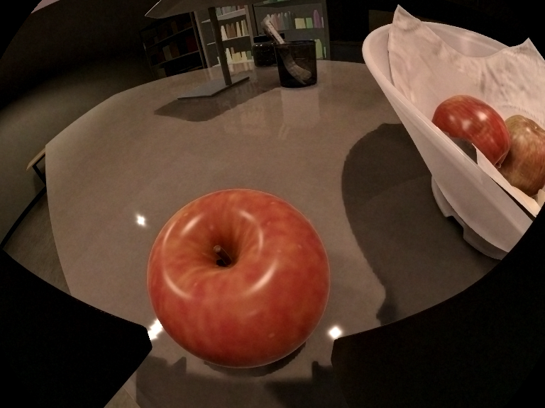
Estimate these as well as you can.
Depth to the black cup @ 294,66, please.
Answer:
379 mm.
Is the point at 502,165 nearer to the point the photo was taken from than the point at 299,218? True or false?
Answer:
False.
What's the depth of the white bowl @ 478,194 in this frame?
Answer:
59 mm.
In this picture, how far from the camera is the red apple @ 243,290?
Answer:
58 mm.
